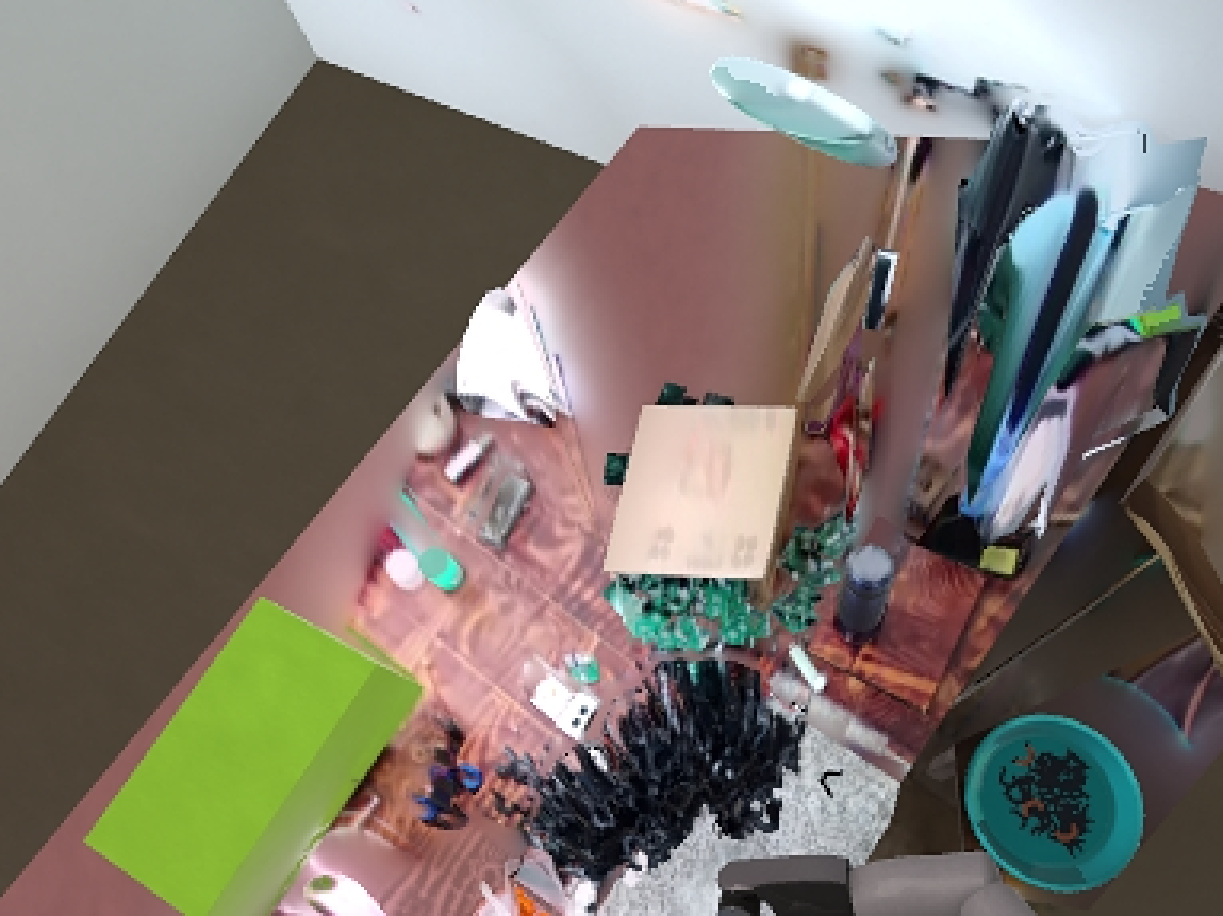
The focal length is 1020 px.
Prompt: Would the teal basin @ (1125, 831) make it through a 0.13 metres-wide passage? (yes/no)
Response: No.

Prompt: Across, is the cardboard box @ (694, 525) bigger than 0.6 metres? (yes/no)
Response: No.

